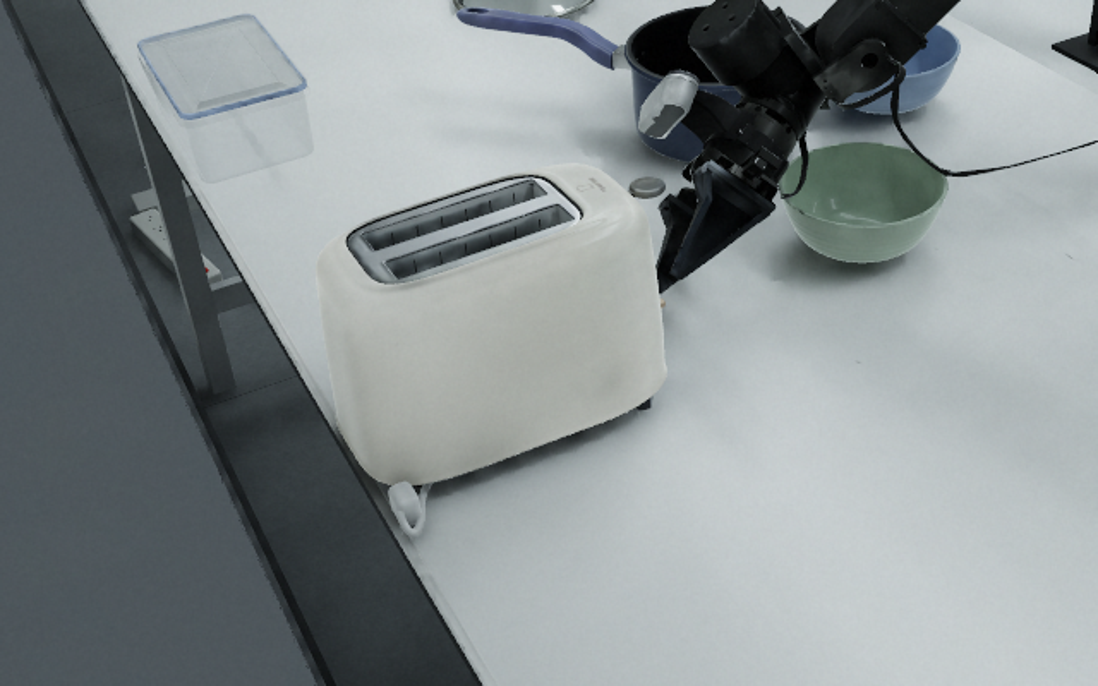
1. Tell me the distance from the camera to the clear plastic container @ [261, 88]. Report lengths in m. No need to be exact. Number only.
1.4
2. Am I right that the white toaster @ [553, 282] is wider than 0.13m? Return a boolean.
true
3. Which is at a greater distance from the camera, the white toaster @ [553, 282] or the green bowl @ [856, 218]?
green bowl
